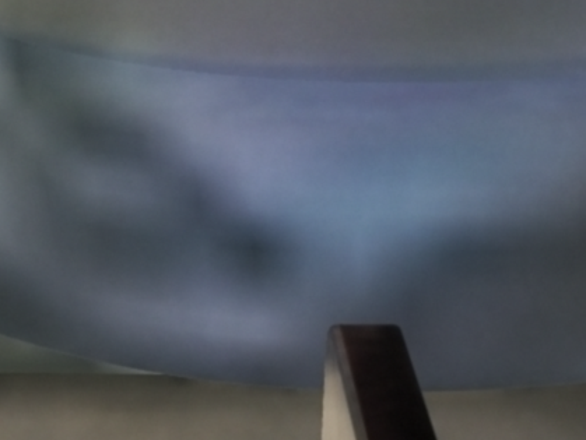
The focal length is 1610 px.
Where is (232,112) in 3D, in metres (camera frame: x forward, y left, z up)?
(0.203, 0.008, 0.013)

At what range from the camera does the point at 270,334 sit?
24.0 centimetres

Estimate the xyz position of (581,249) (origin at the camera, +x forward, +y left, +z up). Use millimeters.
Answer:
(223, -39, -4)

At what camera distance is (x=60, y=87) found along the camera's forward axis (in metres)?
0.205

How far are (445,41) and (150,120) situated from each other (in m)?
0.038

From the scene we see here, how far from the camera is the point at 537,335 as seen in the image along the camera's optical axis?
0.239 meters

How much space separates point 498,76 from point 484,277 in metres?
0.038

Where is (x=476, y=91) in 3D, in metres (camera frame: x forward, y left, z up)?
(0.200, -0.022, 0.016)

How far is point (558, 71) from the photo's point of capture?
19.9cm

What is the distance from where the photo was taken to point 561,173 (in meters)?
0.210

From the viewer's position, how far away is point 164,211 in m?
0.220

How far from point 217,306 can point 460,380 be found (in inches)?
1.58

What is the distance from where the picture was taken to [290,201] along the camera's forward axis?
0.707 feet

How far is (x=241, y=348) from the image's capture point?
0.244 metres

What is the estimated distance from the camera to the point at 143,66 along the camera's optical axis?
0.201 m
